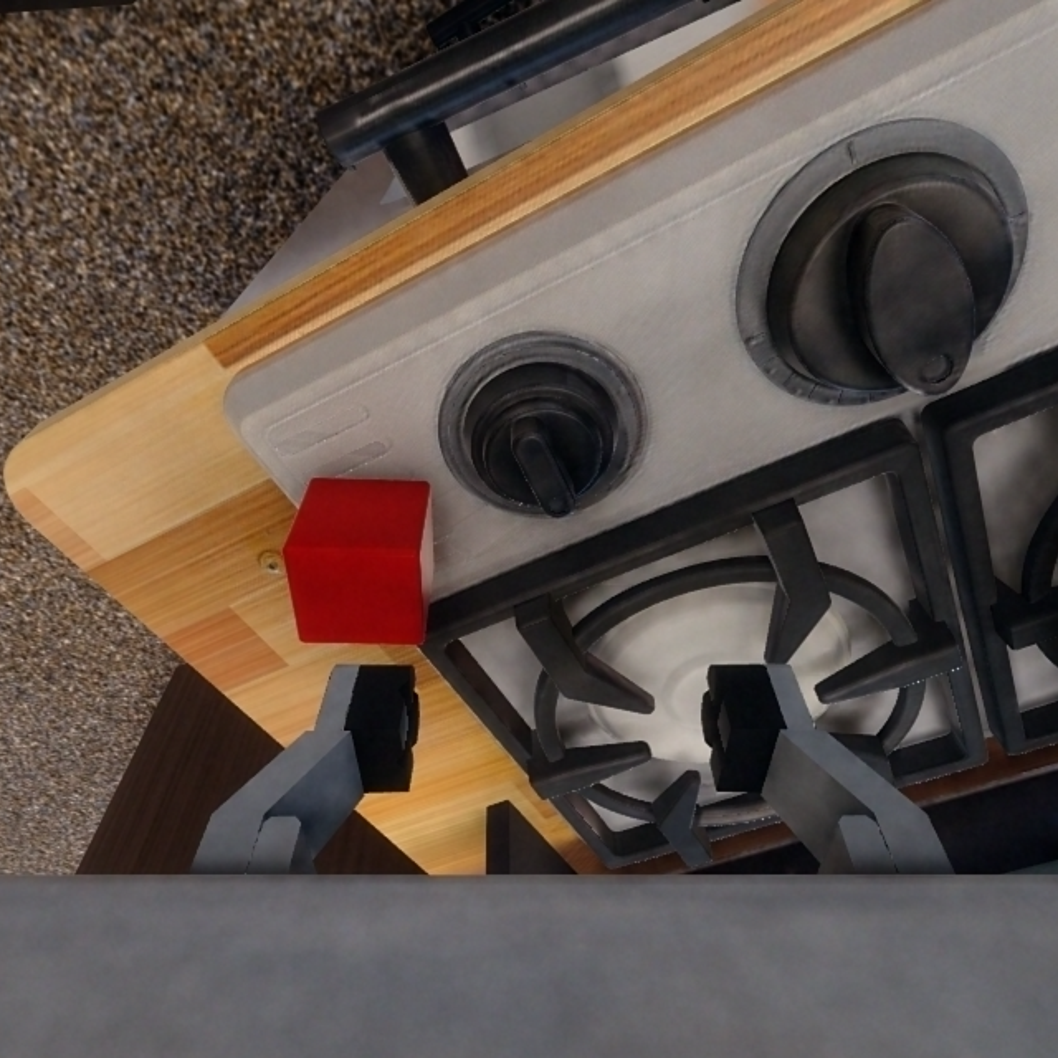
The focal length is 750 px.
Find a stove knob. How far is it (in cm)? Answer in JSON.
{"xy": [936, 260], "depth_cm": 13.5}
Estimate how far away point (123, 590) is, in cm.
22.1
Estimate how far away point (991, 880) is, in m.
0.10
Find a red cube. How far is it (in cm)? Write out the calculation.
Position in the image: (354, 564)
Opposite edges: (357, 479), (357, 644)
Size in the image = 644 - 479 = 165 px
Physical size ≈ 3.9 cm
Depth = focal length * physical size / size in the image = 750 * 3.9 / 165 = 17.7 cm
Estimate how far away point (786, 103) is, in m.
0.14
